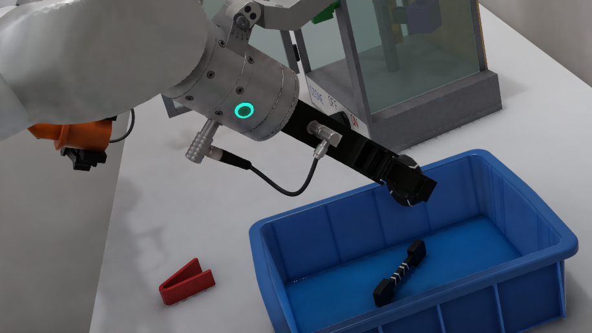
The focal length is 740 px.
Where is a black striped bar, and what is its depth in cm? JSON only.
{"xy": [413, 251], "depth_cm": 68.2}
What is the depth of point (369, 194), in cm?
70.0
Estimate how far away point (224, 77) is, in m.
0.462
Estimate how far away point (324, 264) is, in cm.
71.2
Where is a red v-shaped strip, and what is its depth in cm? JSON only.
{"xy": [174, 288], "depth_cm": 71.7}
